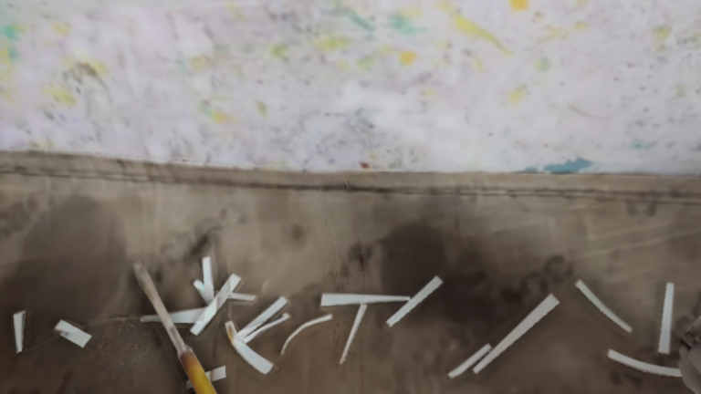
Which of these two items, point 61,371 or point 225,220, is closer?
point 61,371

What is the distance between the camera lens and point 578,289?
0.279 m

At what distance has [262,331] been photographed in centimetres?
26.0

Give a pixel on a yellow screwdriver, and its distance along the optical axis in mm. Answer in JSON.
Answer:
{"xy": [192, 368], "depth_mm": 241}

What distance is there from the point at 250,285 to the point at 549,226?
12.7 cm

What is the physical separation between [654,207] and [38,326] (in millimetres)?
254

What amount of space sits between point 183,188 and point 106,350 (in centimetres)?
7.2

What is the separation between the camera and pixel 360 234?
11.35 inches

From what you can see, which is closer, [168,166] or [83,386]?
[83,386]

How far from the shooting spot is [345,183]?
28.7 cm

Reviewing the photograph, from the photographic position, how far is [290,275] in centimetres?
28.1

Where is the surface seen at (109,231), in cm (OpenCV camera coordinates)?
(-10.0, 1.4, 28.6)

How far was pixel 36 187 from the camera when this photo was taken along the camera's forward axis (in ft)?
0.941

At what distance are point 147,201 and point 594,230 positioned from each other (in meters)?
0.188

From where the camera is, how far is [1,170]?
28.4 cm

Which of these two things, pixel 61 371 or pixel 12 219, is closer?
pixel 61 371

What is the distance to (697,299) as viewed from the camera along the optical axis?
276 mm

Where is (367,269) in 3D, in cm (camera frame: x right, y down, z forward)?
(0.7, 3.0, 28.3)
